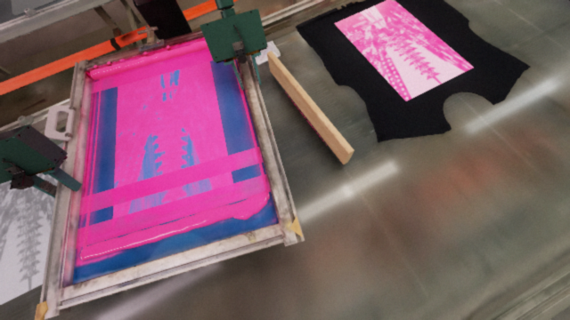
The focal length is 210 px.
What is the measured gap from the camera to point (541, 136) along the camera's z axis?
68.5 centimetres

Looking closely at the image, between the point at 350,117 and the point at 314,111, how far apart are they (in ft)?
0.608

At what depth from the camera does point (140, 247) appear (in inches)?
19.47

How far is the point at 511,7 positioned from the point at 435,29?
0.354m

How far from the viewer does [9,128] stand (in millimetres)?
841

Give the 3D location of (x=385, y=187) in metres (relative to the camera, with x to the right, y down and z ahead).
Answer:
(0.315, 0.085, 0.664)

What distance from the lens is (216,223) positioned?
0.501m

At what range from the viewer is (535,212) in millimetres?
605

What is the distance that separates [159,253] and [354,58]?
93.3cm

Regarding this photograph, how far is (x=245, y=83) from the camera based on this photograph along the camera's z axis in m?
0.622

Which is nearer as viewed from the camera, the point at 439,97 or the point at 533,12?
the point at 439,97

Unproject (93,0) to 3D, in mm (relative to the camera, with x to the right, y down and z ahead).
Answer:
(-1046, -871, 1151)

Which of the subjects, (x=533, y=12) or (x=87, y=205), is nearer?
(x=87, y=205)

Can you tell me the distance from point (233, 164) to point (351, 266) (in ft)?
1.411

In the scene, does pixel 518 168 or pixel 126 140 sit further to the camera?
pixel 518 168

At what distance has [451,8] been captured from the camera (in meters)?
0.924

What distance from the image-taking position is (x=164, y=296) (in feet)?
1.970
